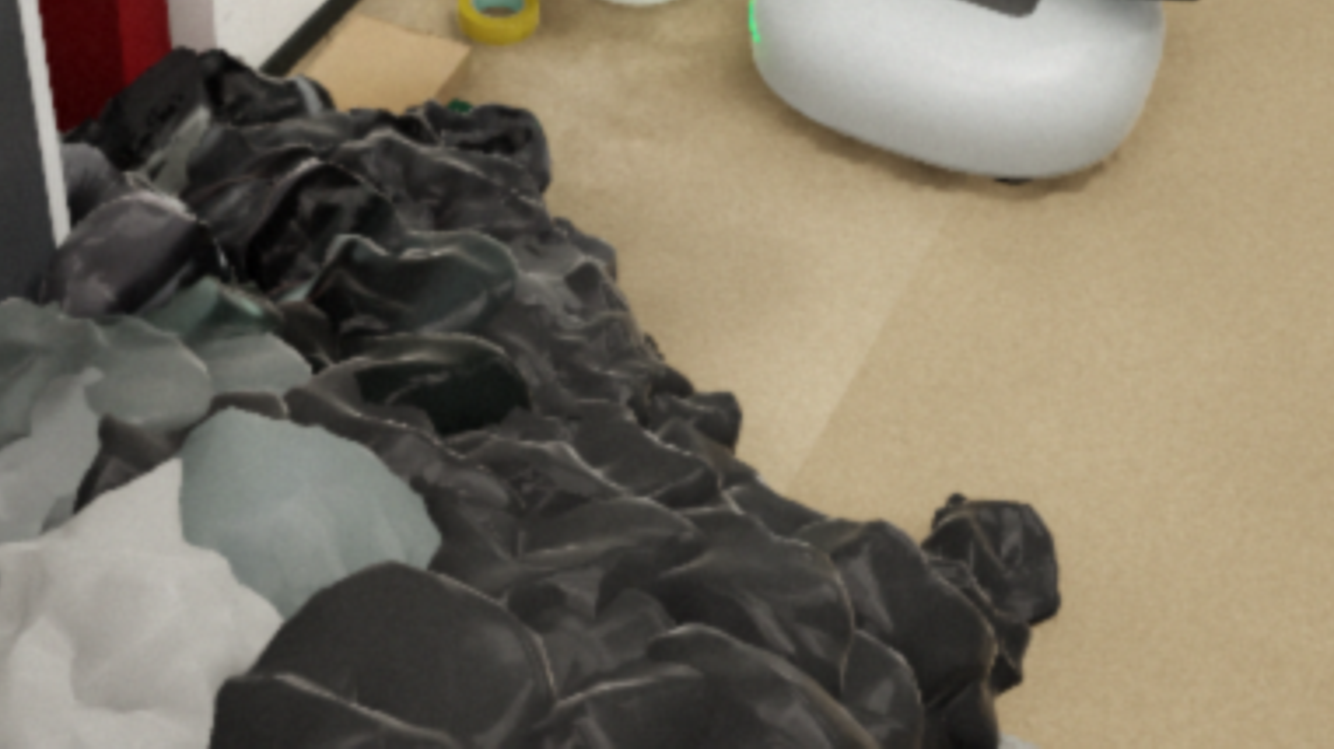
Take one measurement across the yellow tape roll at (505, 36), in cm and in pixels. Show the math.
True size ~ 12.9 cm
Edge pixels: (455, 12), (538, 12)
Size in pixels = 538 - 455 = 83 px
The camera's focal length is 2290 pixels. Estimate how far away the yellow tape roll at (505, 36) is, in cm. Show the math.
Depth = focal length * true size / size in pixels = 2290 * 12.9 / 83 = 355.9 cm
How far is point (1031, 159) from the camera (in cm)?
331.6
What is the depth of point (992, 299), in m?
3.22
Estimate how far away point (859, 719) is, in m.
2.40
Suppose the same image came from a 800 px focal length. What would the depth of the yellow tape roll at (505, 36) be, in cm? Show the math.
Depth = focal length * true size / size in pixels = 800 * 12.9 / 83 = 124.3 cm
